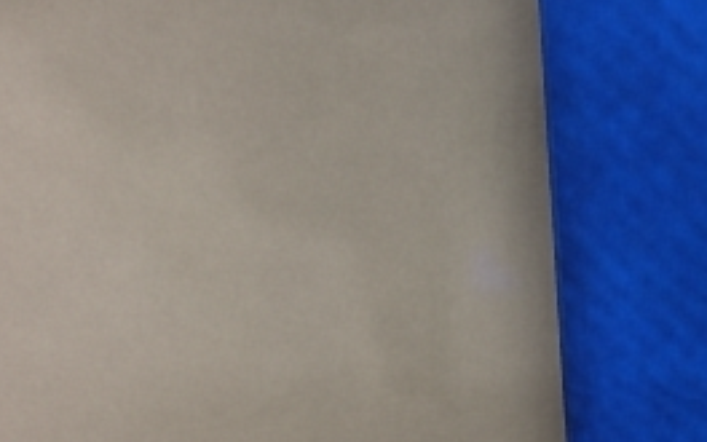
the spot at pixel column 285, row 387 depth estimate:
19.2 cm
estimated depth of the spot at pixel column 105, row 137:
18.5 cm
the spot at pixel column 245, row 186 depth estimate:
18.2 cm
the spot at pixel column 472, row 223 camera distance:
17.5 cm
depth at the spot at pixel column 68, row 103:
18.4 cm
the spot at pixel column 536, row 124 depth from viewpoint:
16.7 cm
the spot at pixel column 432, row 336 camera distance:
18.2 cm
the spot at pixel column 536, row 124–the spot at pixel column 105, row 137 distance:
5.4 cm
